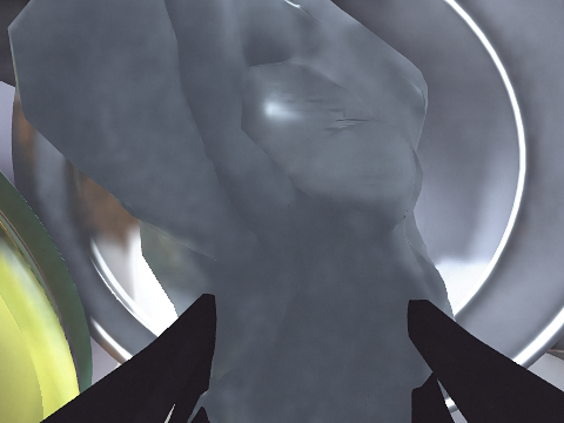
Could you estimate how far the point at 346,391 is from the camera? -> 96 mm
Work out how far the point at 410,66 is from the camera's viewpoint. -> 99 mm
Is the camera closer to the point at 522,44 than to the point at 45,112? Answer yes or no. -> no
Tell me the depth offset from the point at 385,156 to the point at 448,126. -> 81 mm
